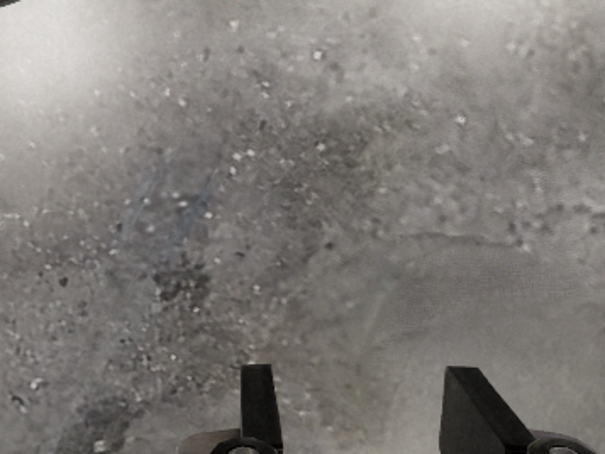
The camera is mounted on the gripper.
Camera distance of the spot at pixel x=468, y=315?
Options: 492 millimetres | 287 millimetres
287 millimetres

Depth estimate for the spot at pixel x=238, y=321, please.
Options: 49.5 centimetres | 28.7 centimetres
28.7 centimetres

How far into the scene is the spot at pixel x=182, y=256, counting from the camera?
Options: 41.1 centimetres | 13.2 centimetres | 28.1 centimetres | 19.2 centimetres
28.1 centimetres

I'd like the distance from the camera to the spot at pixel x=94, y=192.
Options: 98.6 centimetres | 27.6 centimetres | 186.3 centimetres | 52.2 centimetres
27.6 centimetres

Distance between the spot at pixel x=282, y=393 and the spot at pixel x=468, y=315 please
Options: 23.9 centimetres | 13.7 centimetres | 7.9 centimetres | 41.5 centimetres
7.9 centimetres

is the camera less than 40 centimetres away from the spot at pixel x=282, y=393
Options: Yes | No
Yes

